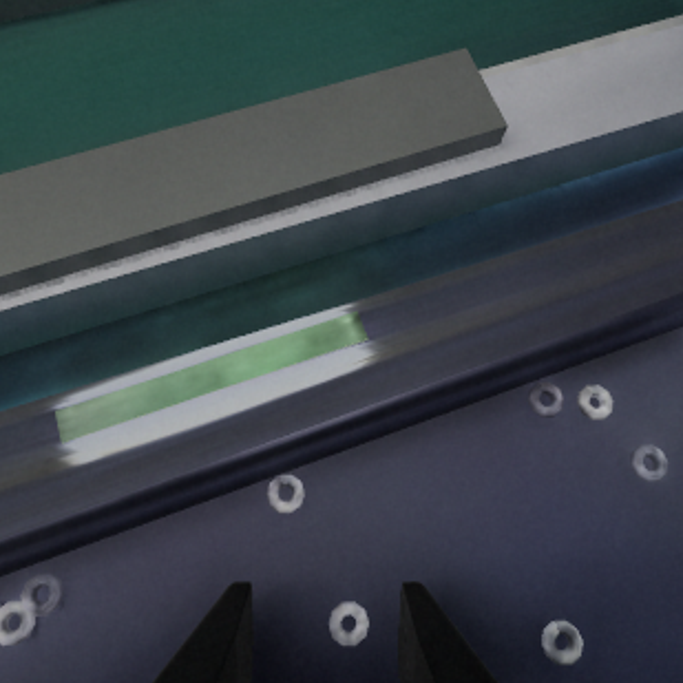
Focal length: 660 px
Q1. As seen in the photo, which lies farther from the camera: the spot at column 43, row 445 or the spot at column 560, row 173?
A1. spot at column 560, row 173

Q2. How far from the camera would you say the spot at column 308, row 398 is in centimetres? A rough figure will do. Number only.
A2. 11

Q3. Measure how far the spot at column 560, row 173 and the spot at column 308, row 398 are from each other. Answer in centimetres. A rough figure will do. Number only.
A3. 7

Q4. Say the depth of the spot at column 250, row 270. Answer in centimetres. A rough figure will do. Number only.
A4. 13

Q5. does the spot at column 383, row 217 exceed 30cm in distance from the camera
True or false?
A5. False

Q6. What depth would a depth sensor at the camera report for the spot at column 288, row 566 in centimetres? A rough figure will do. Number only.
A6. 12

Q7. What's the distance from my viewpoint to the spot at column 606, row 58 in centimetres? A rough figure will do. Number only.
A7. 13

